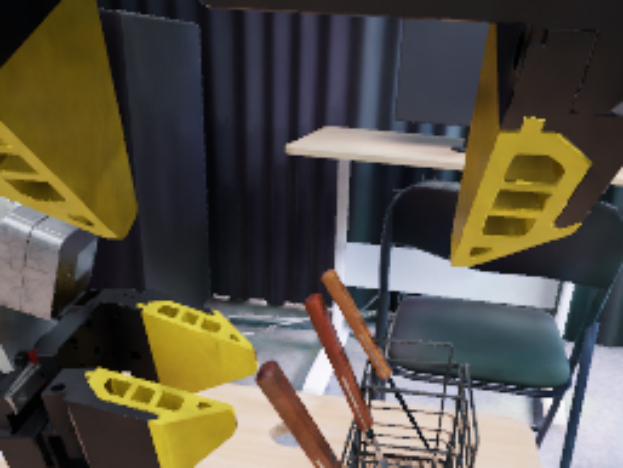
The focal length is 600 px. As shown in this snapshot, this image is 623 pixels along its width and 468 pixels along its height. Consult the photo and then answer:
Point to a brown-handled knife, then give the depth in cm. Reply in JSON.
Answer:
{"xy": [374, 347], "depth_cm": 46.7}

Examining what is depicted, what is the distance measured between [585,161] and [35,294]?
0.217 m

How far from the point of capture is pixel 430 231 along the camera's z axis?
1.022 metres

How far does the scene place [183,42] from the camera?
2.105 m

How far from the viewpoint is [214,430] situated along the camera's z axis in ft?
0.861

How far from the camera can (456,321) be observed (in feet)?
4.346

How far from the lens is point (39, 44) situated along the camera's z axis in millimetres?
152

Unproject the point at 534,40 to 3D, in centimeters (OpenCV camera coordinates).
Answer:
(3.4, -2.8, 9.8)

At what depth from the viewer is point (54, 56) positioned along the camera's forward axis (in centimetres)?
15.7

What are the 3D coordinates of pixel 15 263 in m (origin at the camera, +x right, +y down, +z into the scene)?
(-0.115, 0.015, 0.249)

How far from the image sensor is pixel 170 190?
2043 mm

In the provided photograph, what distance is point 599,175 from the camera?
121 mm
